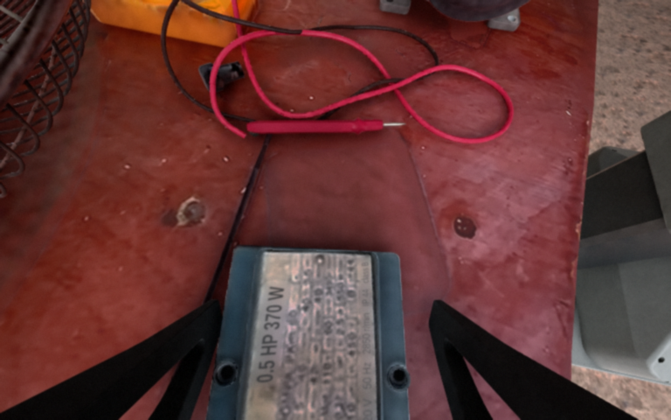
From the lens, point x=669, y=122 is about 0.33 m away.
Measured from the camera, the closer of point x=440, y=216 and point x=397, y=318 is point x=397, y=318.
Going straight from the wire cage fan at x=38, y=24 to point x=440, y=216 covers 0.19 m.
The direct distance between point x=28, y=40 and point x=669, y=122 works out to 0.59 m.
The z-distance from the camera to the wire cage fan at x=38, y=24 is 0.09 m.
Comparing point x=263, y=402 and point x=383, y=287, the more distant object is point x=383, y=287.
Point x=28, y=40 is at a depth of 0.09 m.
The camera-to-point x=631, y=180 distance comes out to 0.38 m.
